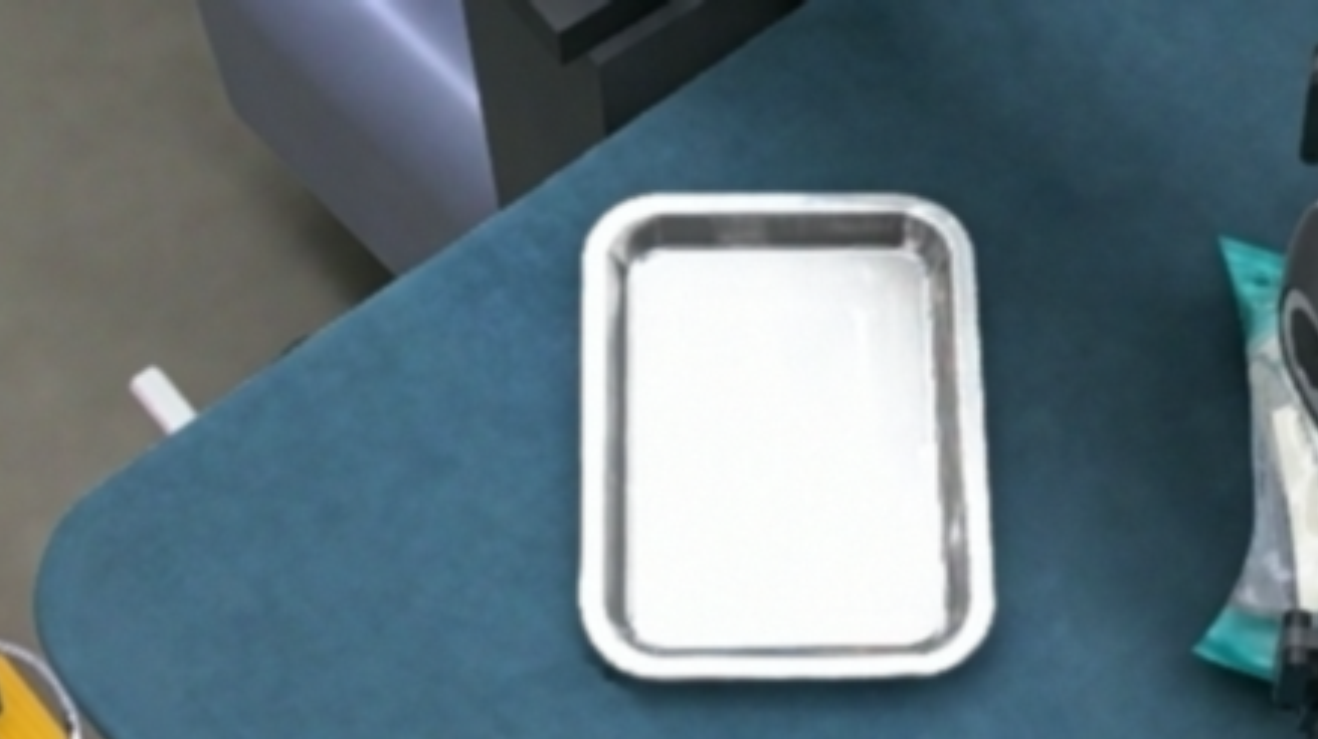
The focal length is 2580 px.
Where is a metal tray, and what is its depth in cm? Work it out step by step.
Position in the image: (764, 345)
Edge pixels: (582, 435), (983, 435)
Size in pixels = 983 − 582 = 401 px
Actual size ≈ 18.9 cm
Distance = focal length × actual size / size in pixels = 2580 × 18.9 / 401 = 121.6 cm
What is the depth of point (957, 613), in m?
1.200
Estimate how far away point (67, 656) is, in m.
1.180
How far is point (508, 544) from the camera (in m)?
1.213
